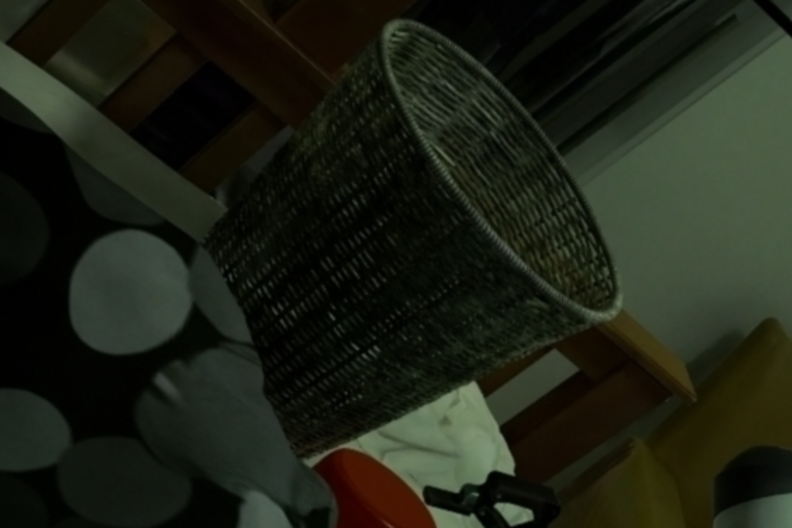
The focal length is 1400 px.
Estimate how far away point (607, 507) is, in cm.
232.1
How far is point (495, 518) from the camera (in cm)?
109.0
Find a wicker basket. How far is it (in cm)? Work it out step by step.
Pixel: (302, 434)
Edges: (330, 91), (468, 384)
Size in the image = sqrt((468 - 330)^2 + (384 - 91)^2) = 324 px
Actual size: about 24.2 cm
Depth = focal length * actual size / size in the image = 1400 * 24.2 / 324 = 104.6 cm
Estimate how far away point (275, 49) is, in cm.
125.5
